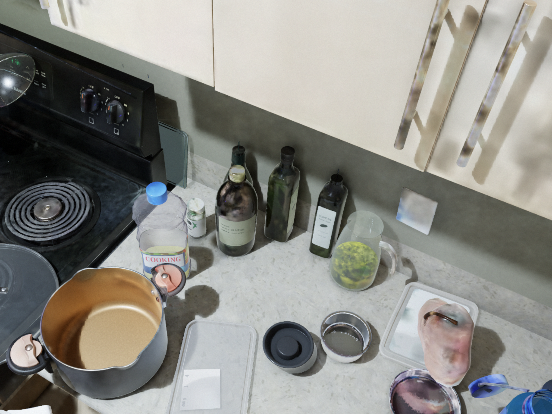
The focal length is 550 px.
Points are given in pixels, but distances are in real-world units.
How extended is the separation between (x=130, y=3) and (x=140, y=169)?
63.1cm

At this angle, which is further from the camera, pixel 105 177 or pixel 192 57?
pixel 105 177

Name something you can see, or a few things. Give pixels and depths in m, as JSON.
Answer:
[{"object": "pot", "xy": [93, 308], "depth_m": 1.188}, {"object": "plastic lid", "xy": [203, 353], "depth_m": 1.139}, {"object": "dark bottle", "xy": [235, 219], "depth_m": 1.210}, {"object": "pitcher", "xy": [359, 271], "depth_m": 1.212}]

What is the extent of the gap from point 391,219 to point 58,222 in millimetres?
763

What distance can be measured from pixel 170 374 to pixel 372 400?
408 millimetres

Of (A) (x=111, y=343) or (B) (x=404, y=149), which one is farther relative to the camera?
(A) (x=111, y=343)

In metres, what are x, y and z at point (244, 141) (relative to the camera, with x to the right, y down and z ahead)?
(-0.073, -0.152, 1.282)

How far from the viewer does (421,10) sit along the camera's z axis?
1.874 feet

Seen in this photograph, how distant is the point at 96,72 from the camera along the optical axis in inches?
47.97

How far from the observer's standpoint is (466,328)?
40.79 inches

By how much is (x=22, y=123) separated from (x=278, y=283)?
2.700ft

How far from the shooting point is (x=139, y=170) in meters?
1.358

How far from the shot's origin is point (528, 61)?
555 millimetres

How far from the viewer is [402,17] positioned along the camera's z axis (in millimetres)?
586

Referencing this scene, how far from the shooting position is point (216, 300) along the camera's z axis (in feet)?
4.045

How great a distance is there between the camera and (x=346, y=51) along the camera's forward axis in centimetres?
64.6

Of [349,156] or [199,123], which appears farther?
[199,123]

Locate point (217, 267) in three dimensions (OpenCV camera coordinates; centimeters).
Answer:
(-13.8, 14.2, 129.4)
